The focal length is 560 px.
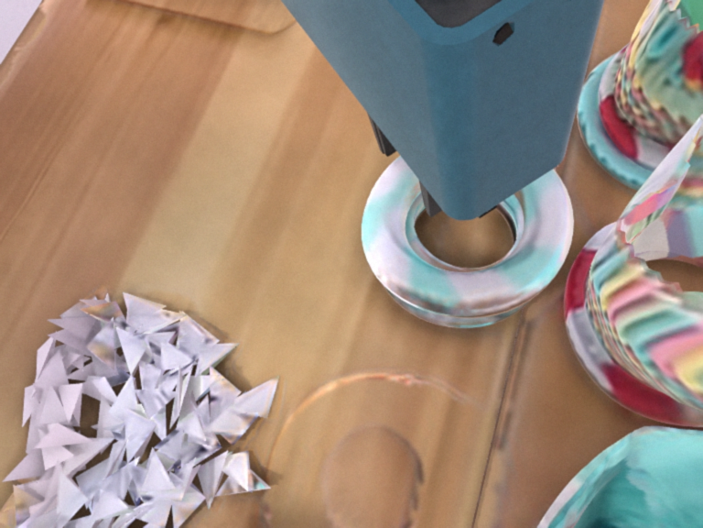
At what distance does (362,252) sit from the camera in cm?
30.6

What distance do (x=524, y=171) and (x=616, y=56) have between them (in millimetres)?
180

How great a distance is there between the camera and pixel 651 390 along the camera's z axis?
0.805 feet

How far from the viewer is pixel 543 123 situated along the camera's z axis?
0.503ft

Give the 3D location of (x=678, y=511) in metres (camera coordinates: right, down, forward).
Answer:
(0.112, 0.085, 0.191)

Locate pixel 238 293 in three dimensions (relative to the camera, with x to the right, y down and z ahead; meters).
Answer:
(-0.063, 0.016, 0.308)

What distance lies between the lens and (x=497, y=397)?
26.6 cm

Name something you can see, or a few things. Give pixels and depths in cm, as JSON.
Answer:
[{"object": "turquoise white ring", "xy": [399, 276], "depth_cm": 26.2}, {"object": "white paper triangle", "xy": [133, 343], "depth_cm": 29.5}]

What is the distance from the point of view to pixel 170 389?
0.919 ft

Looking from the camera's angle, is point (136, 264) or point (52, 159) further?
point (52, 159)

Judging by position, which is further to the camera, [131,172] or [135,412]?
[131,172]

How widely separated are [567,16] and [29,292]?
12.75 inches

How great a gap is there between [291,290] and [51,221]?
165mm

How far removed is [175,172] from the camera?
1.137 feet

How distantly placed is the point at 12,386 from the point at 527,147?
0.298m

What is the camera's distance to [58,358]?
29.2cm

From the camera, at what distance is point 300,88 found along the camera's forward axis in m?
0.357

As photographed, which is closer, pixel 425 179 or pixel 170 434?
pixel 425 179
